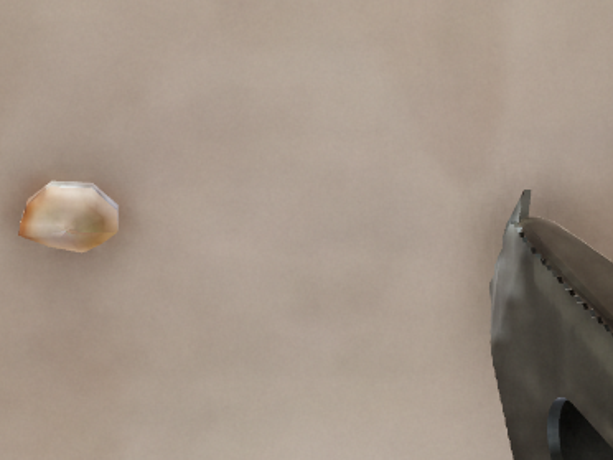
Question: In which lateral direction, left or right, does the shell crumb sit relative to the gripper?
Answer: Left

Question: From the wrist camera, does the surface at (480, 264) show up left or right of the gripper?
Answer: Right

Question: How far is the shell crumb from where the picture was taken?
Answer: ~107 mm

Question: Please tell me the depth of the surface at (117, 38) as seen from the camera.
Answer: ~96 mm

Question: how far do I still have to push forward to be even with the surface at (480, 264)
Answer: ~11 mm

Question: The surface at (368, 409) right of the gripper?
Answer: Yes

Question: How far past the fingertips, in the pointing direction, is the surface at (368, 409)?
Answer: ~12 mm

